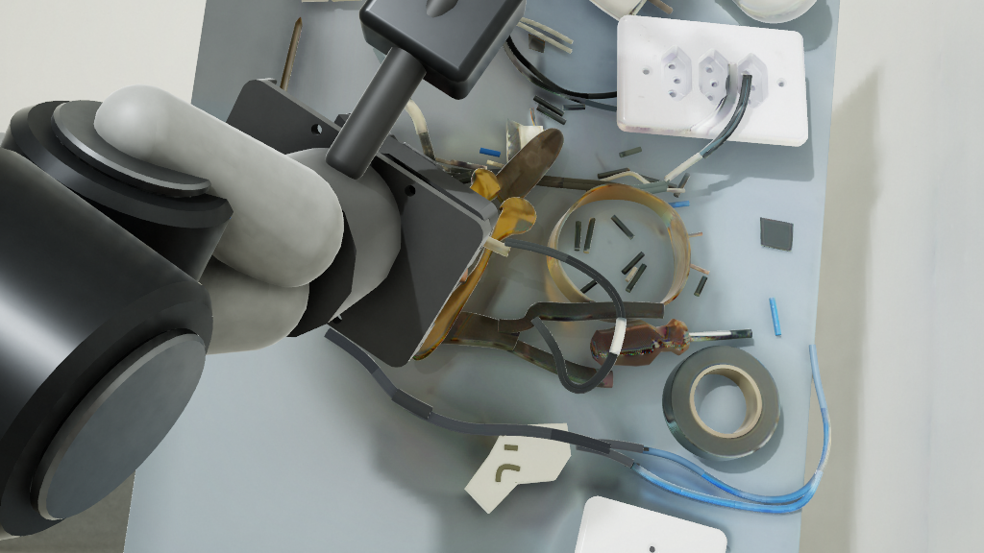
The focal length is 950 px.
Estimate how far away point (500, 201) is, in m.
0.57
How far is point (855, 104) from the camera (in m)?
1.11
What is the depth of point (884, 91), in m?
1.04
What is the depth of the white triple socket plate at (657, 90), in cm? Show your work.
Real span ≈ 11.7 cm
Opposite edges: (617, 72), (806, 88)
Apparent span = √((806 - 617)² + (88 - 72)²) = 190 px
Depth = focal length · real span / apparent span = 950 · 11.7 / 190 = 58.5 cm
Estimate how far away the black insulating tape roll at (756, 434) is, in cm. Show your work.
Real span ≈ 6.7 cm
Opposite edges: (668, 430), (772, 378)
Apparent span = √((772 - 668)² + (430 - 378)²) = 116 px
Depth = focal length · real span / apparent span = 950 · 6.7 / 116 = 54.9 cm
